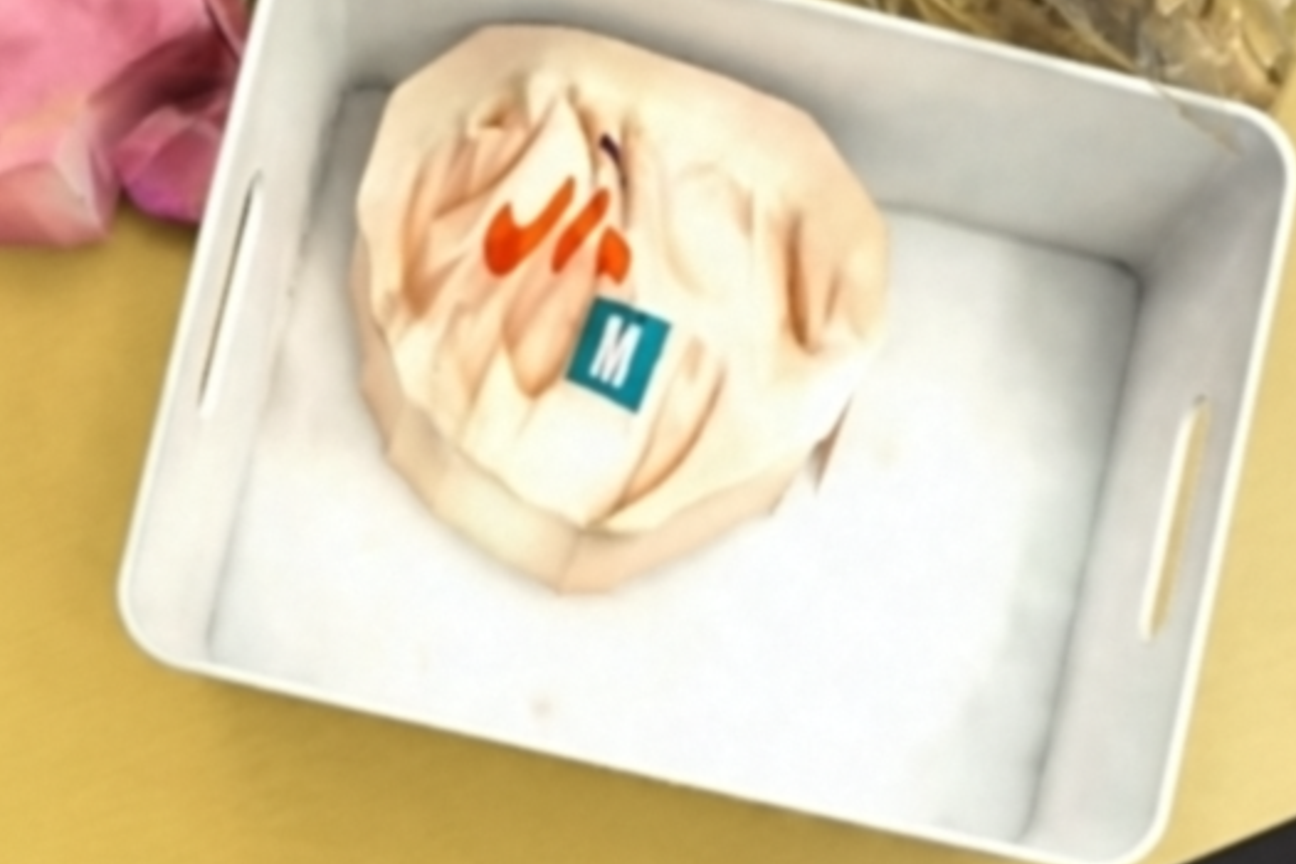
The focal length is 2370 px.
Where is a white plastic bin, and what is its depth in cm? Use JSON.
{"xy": [1089, 275], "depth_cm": 102.1}
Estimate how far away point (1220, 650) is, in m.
1.019
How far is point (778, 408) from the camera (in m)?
0.937
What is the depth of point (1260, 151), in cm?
88.1
